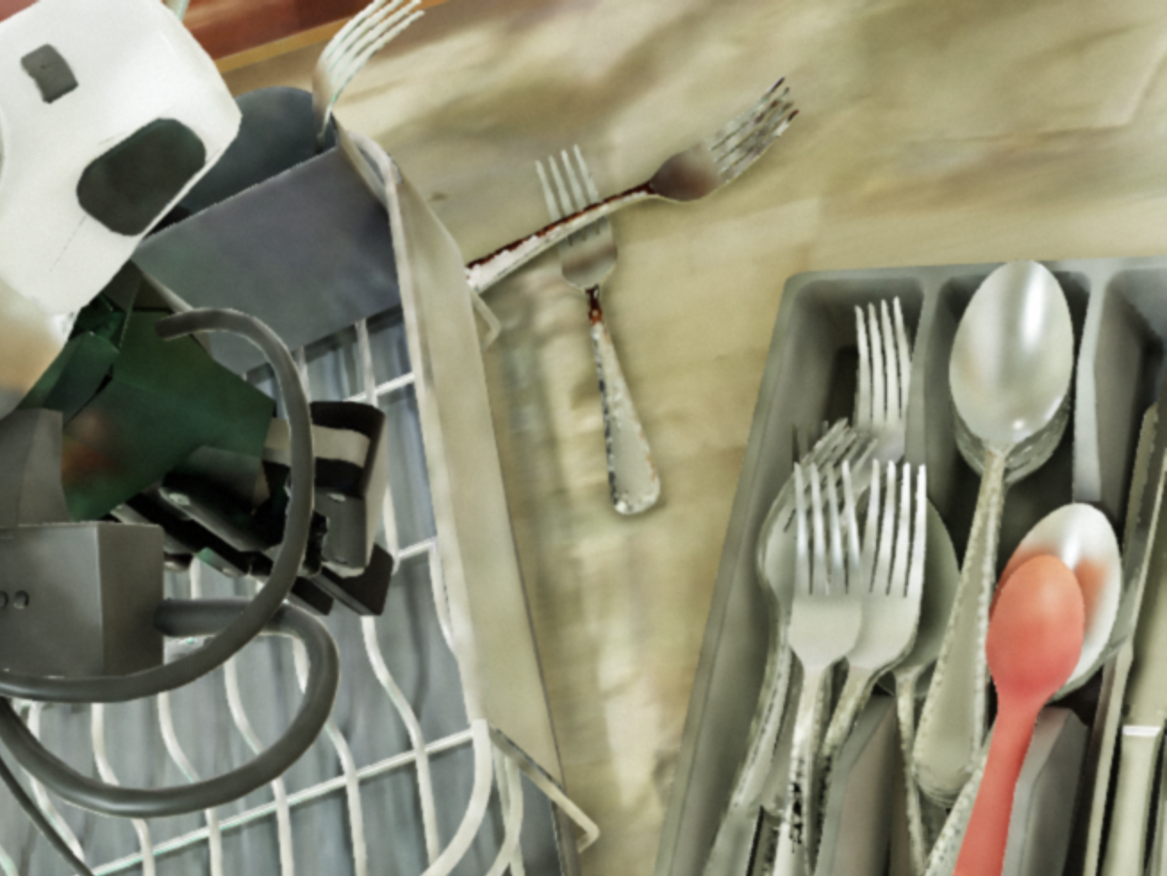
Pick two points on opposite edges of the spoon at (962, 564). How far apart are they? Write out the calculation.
Actual size ≈ 19.4 cm
Endpoints: (913, 768), (1035, 262)
Size in the image = √((1035 - 913)² + (768 - 262)²) = 520 px
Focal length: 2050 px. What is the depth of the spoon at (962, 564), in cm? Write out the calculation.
Depth = focal length × actual size / size in the image = 2050 × 19.4 / 520 = 76.5 cm
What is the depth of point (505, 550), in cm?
77.7
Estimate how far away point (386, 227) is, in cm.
83.7
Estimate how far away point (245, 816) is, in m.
0.793
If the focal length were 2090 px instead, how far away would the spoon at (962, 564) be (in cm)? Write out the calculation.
Depth = focal length × actual size / size in the image = 2090 × 19.4 / 520 = 78.0 cm
